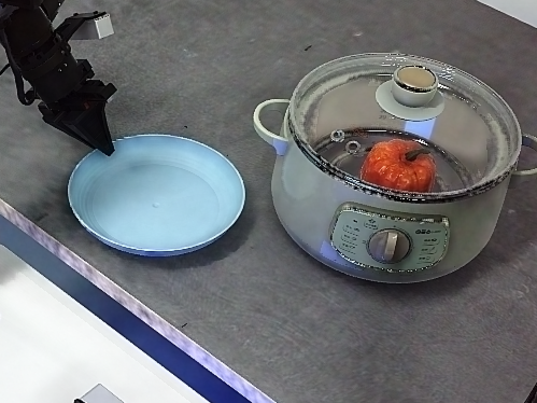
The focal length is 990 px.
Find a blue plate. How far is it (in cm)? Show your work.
Location: (136, 195)
Opposite edges: (68, 195), (245, 195)
Apparent size = 245 − 68 = 177 px
True size ≈ 19.8 cm
Depth = focal length × true size ÷ apparent size = 990 × 19.8 ÷ 177 = 110.7 cm
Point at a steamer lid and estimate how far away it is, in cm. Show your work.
Location: (401, 105)
Opposite edges: (291, 97), (518, 154)
Apparent size = √((518 − 291)² + (154 − 97)²) = 234 px
True size ≈ 23.5 cm
Depth = focal length × true size ÷ apparent size = 990 × 23.5 ÷ 234 = 99.4 cm
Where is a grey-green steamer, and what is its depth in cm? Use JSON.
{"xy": [305, 198], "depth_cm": 102.6}
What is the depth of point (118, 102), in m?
1.263
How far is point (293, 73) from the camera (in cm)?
131.4
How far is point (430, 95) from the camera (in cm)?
98.7
